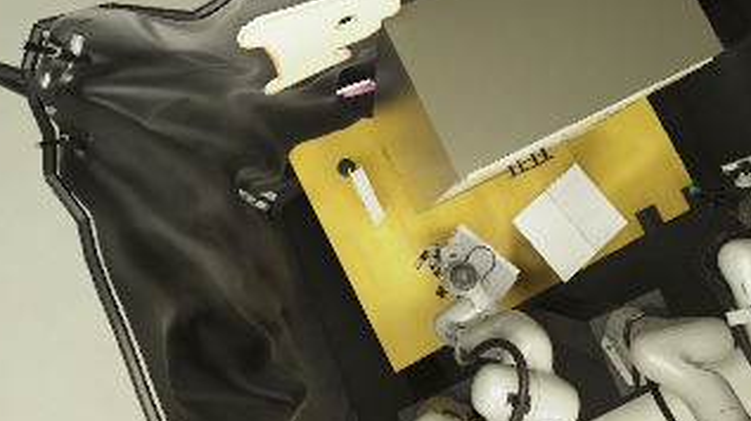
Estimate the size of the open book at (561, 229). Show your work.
Physical span ≈ 29.9 cm
Opposite edges: (538, 252), (601, 192)
Span in pixels = √((601 - 538)² + (252 - 192)²) = 87 px
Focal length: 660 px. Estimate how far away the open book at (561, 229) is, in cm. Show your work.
Depth = focal length · physical span / span in pixels = 660 · 29.9 / 87 = 226.8 cm
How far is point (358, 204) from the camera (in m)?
2.137
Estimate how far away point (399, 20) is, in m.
1.141
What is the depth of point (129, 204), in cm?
93.1
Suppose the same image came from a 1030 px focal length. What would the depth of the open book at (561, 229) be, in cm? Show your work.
Depth = focal length · physical span / span in pixels = 1030 · 29.9 / 87 = 354.0 cm
